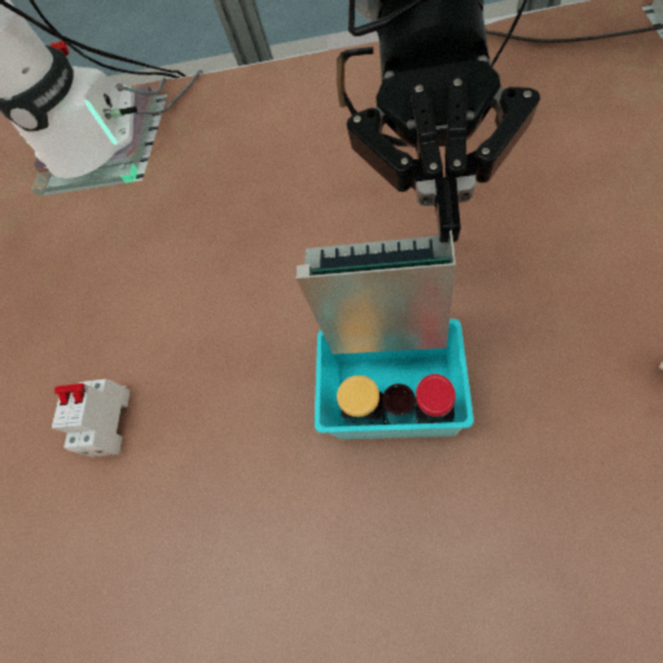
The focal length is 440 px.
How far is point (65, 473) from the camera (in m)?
0.527
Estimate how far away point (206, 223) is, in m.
0.669
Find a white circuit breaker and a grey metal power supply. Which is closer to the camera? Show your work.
White circuit breaker: pixel (84, 402), depth ≈ 48.0 cm
Grey metal power supply: pixel (378, 310), depth ≈ 32.1 cm
Comparison: 32.1 < 48.0
Closer to the camera: grey metal power supply
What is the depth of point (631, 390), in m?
0.446
